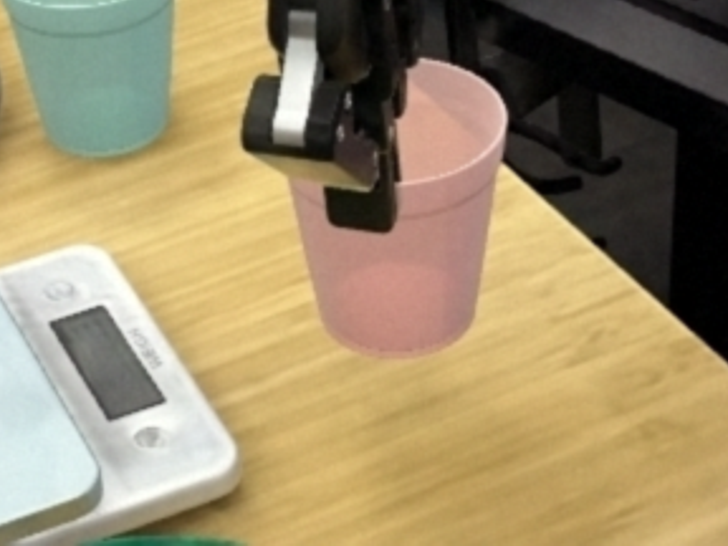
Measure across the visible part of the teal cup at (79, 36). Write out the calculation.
Physical size ≈ 6.5 cm
Opposite edges: (15, 36), (171, 36)
Apparent size = 171 - 15 = 156 px
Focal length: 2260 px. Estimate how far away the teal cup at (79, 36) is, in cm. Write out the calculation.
Depth = focal length × physical size / apparent size = 2260 × 6.5 / 156 = 94.2 cm
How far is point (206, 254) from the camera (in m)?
0.906
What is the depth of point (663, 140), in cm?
222.4
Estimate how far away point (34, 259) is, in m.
0.886
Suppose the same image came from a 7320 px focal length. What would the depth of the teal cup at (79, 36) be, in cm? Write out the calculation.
Depth = focal length × physical size / apparent size = 7320 × 6.5 / 156 = 305.0 cm
